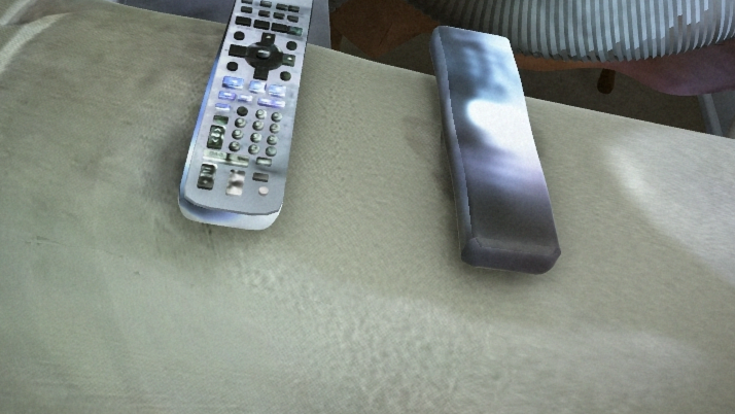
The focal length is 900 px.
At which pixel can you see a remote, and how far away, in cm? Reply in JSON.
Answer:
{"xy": [247, 196], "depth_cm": 44.5}

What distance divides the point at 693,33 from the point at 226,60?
566mm

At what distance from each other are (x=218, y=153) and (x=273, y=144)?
30mm

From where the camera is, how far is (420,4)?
0.956 meters

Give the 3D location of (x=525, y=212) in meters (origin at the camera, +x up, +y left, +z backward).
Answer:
(-0.003, -0.083, -0.473)

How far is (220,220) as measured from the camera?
1.458 feet

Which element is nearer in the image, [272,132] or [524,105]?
[272,132]

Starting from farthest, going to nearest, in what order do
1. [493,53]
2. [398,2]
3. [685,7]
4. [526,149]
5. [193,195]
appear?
[398,2], [685,7], [493,53], [526,149], [193,195]

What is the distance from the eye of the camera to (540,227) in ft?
1.538

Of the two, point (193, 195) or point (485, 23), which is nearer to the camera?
point (193, 195)

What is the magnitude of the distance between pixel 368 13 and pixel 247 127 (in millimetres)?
716

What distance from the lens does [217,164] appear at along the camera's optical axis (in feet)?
1.494

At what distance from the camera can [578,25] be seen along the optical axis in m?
0.888

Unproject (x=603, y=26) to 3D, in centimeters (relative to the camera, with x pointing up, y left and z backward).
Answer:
(17.8, -23.3, -88.3)

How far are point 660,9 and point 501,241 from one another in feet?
1.686

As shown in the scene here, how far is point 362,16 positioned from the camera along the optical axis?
45.98 inches

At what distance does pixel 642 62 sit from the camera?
1.190 meters

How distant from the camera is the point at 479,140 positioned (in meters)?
0.504
